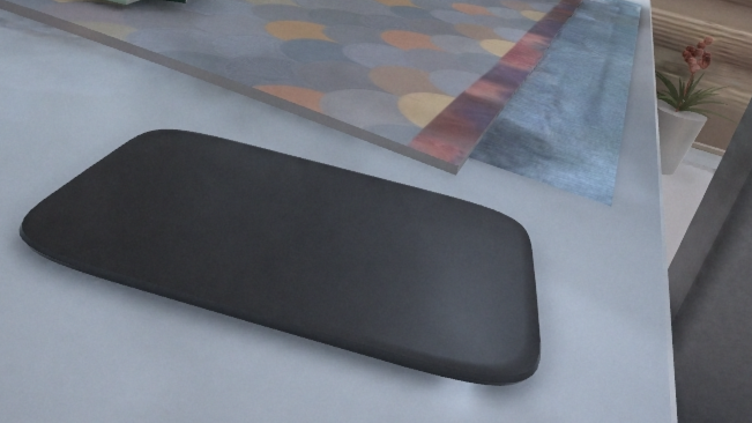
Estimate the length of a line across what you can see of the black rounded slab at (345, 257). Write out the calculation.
True size ≈ 16.5 cm
Opposite edges: (71, 179), (538, 313)
Apparent size = sqrt((538 - 71)^2 + (313 - 179)^2) = 486 px
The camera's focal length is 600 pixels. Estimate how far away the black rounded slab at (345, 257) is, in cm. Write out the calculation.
Depth = focal length * true size / apparent size = 600 * 16.5 / 486 = 20.4 cm
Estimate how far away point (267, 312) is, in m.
0.169
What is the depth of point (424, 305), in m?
0.183
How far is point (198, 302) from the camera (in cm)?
17.1
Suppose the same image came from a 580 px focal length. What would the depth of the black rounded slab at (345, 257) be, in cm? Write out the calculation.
Depth = focal length * true size / apparent size = 580 * 16.5 / 486 = 19.7 cm
